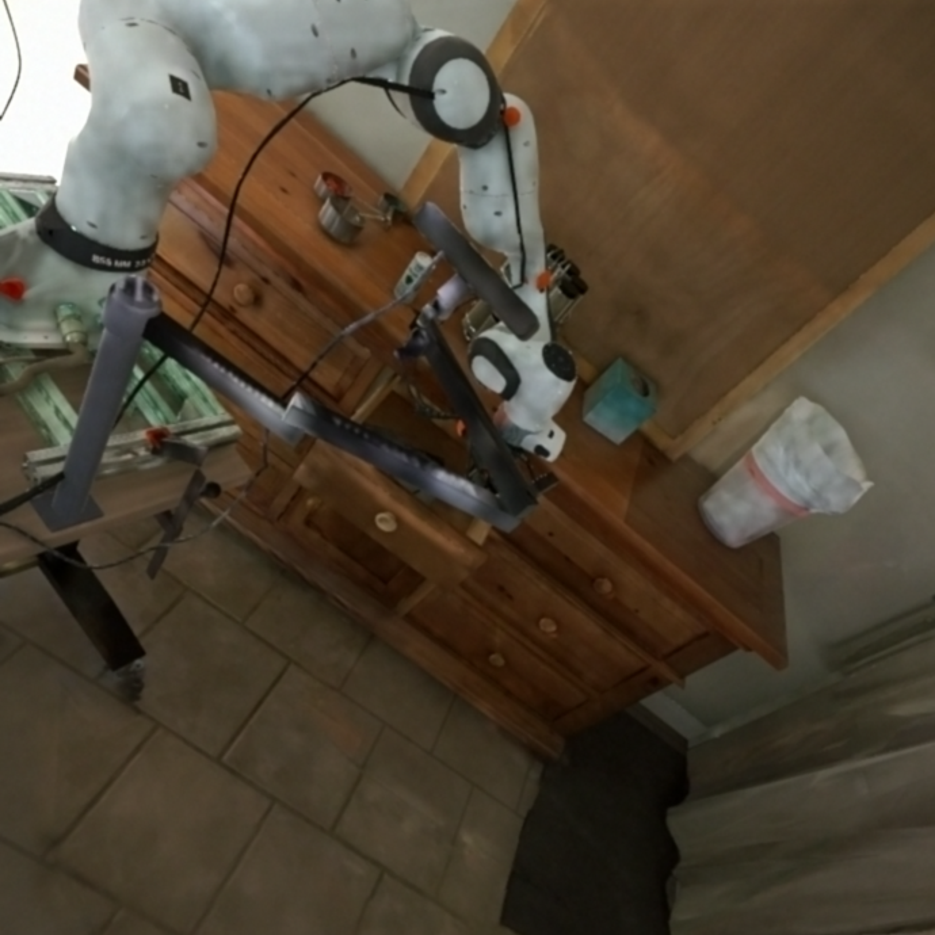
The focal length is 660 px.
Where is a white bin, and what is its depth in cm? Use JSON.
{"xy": [802, 445], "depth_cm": 139.8}
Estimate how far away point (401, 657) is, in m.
1.918
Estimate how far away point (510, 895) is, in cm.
171.3
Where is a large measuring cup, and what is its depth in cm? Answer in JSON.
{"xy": [351, 220], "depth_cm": 134.2}
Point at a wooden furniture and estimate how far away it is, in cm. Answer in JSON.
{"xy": [533, 678], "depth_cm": 182.0}
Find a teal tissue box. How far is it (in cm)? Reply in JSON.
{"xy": [611, 411], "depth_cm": 148.9}
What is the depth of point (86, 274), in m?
0.817
